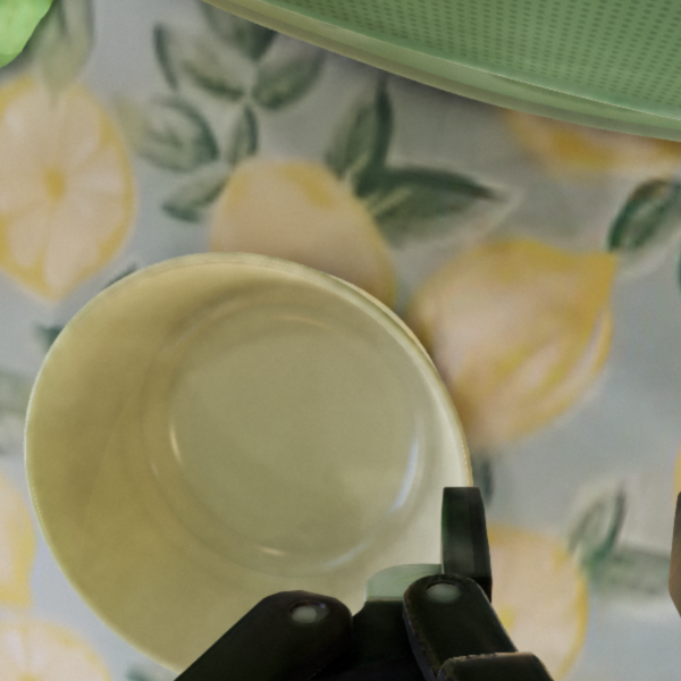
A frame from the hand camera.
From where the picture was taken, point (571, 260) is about 31.0 centimetres away.
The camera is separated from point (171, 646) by 31.3 centimetres.
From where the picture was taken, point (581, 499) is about 32.7 centimetres away.
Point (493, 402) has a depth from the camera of 32.8 centimetres.
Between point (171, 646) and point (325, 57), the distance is 20.7 centimetres.
